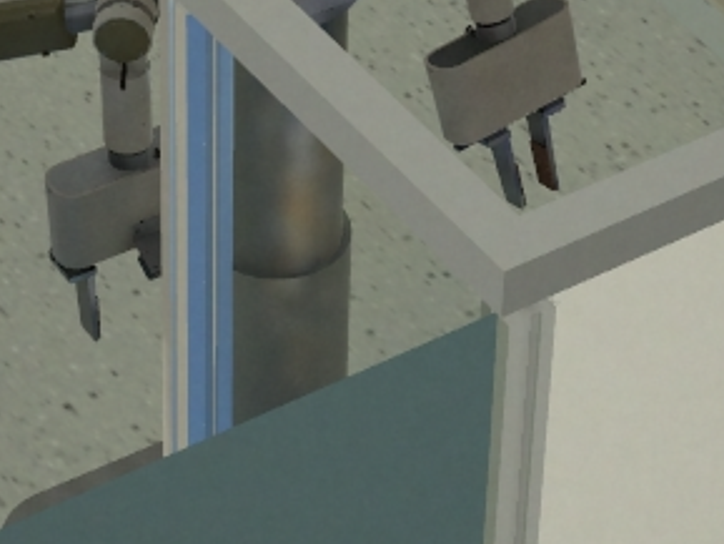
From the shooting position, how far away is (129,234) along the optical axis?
3.51m

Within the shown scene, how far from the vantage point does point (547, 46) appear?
3.80 metres

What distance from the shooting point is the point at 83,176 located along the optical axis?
136.80 inches

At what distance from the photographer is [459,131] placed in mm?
3786

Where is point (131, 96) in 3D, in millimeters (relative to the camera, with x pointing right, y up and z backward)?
(-192, 146, -3424)

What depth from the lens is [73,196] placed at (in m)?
3.46

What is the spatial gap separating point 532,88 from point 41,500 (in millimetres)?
1192

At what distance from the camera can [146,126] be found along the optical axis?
3455 millimetres

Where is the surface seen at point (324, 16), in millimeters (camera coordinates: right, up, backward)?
(-37, 249, -4005)

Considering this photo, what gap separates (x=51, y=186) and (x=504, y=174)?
1.826 feet

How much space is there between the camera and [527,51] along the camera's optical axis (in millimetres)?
3789

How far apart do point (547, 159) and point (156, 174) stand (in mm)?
511

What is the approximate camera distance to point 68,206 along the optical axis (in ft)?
11.36

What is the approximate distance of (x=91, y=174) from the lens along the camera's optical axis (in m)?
3.48

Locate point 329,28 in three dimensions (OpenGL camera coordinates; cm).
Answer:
(-3.2, 23.9, -404.3)
